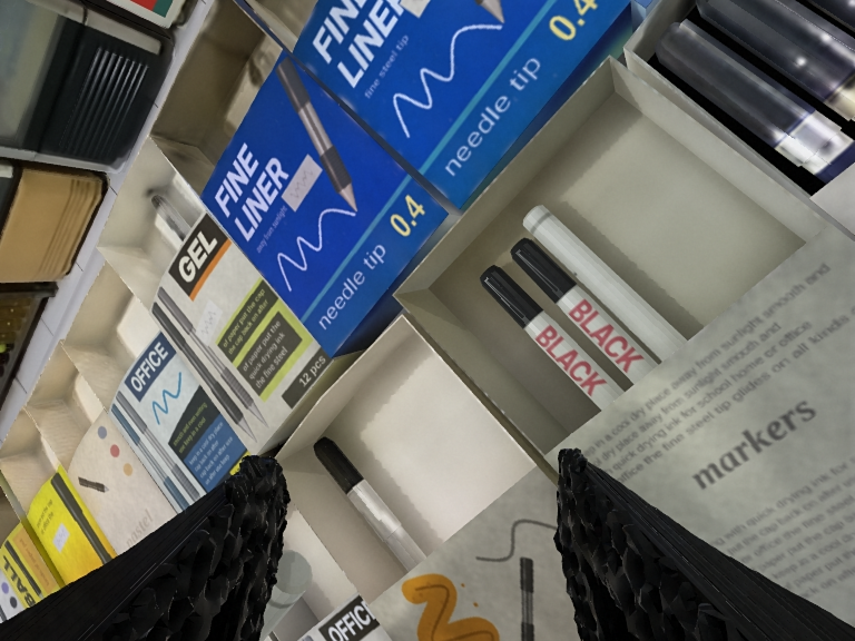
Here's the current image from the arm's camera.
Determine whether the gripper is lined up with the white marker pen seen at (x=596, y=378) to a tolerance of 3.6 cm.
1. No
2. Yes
1
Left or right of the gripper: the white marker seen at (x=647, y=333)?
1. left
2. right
2
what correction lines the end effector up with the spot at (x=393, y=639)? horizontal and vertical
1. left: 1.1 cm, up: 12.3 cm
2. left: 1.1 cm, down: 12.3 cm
2
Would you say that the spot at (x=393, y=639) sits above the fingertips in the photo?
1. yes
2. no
2
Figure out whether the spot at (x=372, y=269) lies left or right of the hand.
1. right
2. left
2
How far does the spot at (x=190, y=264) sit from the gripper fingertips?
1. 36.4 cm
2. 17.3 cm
2
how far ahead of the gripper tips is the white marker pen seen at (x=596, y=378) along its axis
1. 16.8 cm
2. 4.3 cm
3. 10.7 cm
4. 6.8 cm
4
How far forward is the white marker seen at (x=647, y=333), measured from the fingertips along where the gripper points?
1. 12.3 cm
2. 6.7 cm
2
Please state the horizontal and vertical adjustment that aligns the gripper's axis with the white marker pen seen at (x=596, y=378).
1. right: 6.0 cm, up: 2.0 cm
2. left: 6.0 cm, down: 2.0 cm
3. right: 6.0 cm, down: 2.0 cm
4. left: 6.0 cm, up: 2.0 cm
3
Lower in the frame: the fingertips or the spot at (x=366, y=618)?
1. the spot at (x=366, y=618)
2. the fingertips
1
